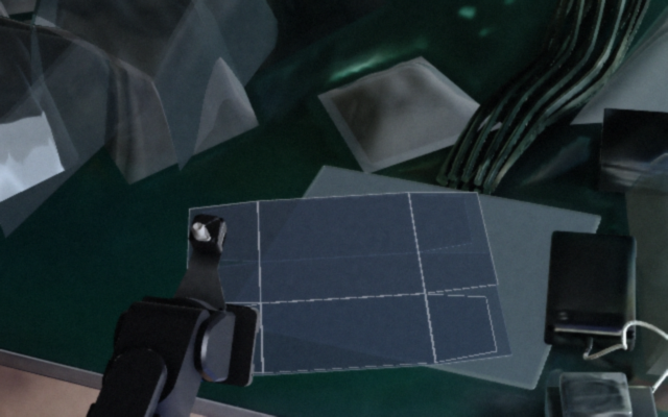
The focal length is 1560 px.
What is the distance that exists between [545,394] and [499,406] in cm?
4.5

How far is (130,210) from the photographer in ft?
5.47

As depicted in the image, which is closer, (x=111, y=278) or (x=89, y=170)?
(x=111, y=278)

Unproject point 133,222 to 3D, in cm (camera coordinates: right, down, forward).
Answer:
(-21.2, 1.5, 164.8)

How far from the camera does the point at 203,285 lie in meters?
1.32

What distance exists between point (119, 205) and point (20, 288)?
0.16m

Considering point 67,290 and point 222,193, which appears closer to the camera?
point 67,290

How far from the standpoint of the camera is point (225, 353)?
1275 mm

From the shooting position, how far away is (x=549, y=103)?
1.80 meters

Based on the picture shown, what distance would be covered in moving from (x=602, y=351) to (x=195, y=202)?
0.49 metres

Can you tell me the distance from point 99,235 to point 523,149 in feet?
1.53

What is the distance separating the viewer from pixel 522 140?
170.5 cm

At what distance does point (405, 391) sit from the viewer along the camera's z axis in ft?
4.67

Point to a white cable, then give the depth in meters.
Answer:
(596, 354), 1.407 meters

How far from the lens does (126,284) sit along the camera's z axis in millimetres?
1564

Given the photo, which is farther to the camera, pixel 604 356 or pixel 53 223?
pixel 53 223

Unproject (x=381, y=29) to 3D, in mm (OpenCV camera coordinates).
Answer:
(60, -225, 1966)

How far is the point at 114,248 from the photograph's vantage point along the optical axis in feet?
5.29
